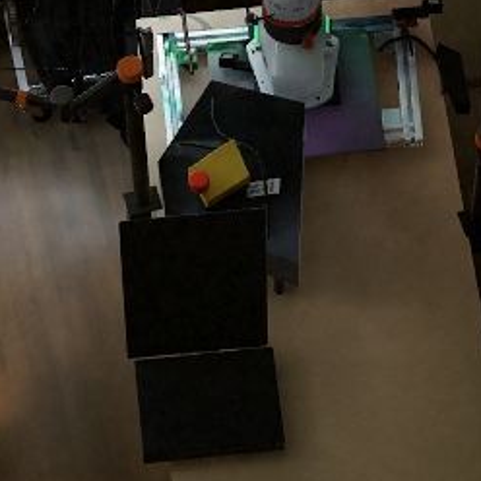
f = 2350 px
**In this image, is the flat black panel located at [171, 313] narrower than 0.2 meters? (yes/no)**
No.

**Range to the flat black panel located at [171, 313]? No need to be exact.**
4.4 meters.

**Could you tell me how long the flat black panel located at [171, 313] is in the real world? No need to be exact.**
0.5 meters.

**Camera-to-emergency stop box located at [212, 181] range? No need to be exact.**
4.4 meters.

